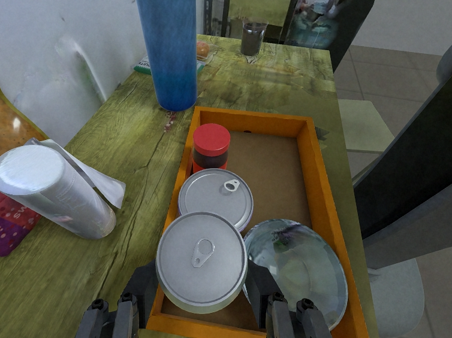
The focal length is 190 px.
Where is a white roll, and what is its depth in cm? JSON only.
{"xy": [40, 171], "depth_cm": 20.0}
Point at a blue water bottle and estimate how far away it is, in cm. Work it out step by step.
Position in the image: (172, 54)
Edges: (147, 56), (196, 55)
Apparent span = sqrt((196 - 147)^2 + (56 - 55)^2) = 49 px
Real span: about 10.0 cm
Depth = focal length * real span / apparent span = 190 * 10.0 / 49 = 38.8 cm
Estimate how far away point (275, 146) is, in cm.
41.9
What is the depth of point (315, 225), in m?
0.313
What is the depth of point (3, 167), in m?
0.203
